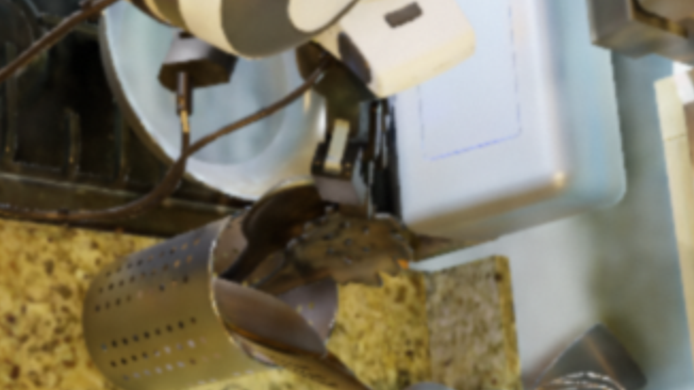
the point at (318, 7) depth (from camera):
59.0 cm
range to the point at (661, 348):
106.8 cm
the point at (480, 378) vs the point at (358, 222) nearer:
The point at (358, 222)
distance from camera to the point at (526, 316):
118.3 cm
viewer distance to the point at (156, 56):
106.0 cm
depth of the point at (237, 107):
110.9 cm
the point at (480, 378) ↔ the point at (318, 7) distance:
66.9 cm
